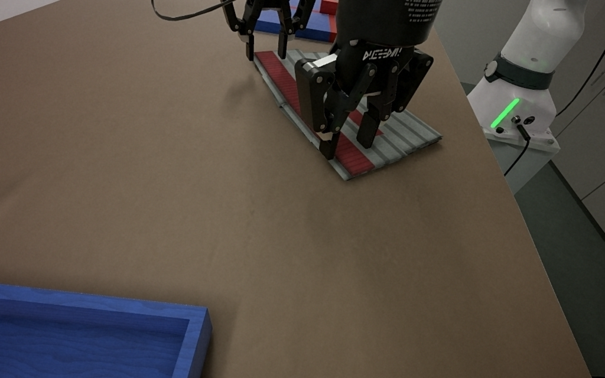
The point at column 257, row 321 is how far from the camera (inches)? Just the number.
8
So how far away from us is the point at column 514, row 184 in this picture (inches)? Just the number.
30
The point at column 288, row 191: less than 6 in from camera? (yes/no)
no
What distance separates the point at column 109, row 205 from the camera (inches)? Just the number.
10
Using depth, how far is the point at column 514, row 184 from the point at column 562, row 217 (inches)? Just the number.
37
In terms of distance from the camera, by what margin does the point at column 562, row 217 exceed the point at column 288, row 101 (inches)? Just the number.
39
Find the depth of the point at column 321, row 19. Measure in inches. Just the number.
25
